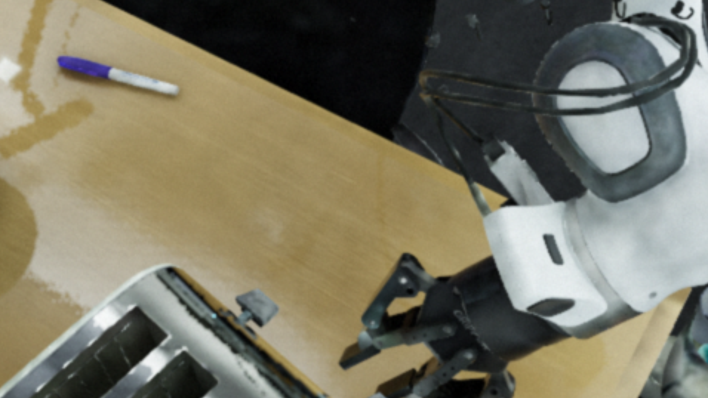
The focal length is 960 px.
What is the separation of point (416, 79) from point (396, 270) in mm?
424

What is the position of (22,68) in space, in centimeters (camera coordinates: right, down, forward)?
(-35.5, -14.0, 102.4)

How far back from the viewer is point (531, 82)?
6.660 ft

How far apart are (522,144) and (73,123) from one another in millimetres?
1148

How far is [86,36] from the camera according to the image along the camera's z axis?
3.437 ft

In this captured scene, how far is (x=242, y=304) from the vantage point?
0.71 meters

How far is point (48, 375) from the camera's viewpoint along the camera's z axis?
25.16 inches

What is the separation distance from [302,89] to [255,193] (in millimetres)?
289

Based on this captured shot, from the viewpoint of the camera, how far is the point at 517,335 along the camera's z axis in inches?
25.46

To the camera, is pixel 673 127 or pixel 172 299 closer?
pixel 673 127

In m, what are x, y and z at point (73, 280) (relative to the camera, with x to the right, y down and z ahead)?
(-0.257, 0.075, 0.881)

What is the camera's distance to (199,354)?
64.6 cm

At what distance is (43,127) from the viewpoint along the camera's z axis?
0.98 metres

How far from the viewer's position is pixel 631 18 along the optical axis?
2.052ft

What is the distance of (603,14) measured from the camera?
2.13 meters

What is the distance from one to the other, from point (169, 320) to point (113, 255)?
0.837 ft

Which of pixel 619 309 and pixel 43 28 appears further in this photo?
pixel 43 28

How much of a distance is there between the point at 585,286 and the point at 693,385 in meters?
0.95

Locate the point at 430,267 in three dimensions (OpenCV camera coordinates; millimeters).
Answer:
(70, 62, 878)

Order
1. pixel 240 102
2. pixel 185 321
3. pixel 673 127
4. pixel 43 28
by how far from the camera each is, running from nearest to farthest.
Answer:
pixel 673 127 → pixel 185 321 → pixel 240 102 → pixel 43 28

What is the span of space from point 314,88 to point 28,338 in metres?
0.48

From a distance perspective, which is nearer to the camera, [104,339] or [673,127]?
[673,127]

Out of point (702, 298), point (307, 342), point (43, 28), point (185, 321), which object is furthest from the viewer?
point (702, 298)
